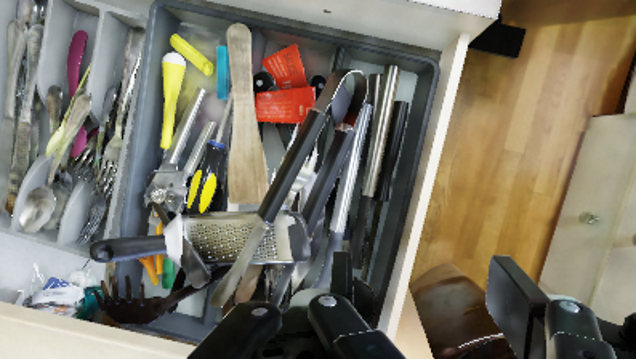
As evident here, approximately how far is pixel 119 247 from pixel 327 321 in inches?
19.33

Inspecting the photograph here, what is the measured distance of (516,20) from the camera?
121.8 centimetres

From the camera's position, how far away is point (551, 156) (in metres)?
1.239

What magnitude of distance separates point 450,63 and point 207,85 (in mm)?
294

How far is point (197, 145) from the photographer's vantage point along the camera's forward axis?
0.545 metres

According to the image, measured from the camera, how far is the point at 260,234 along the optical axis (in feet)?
1.610

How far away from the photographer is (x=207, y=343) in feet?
0.321

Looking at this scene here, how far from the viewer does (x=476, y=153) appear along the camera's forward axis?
125.7cm

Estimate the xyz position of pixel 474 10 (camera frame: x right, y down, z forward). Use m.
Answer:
(0.139, -0.146, 0.391)

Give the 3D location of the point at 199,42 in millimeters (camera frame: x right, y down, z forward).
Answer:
(-145, -165, 560)

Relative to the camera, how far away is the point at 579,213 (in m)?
1.145

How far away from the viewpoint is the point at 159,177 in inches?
21.89

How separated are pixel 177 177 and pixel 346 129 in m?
0.223

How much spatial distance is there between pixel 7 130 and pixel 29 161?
4.5 centimetres

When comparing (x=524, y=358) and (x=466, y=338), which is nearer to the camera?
(x=524, y=358)

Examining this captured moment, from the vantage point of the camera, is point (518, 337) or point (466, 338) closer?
point (518, 337)
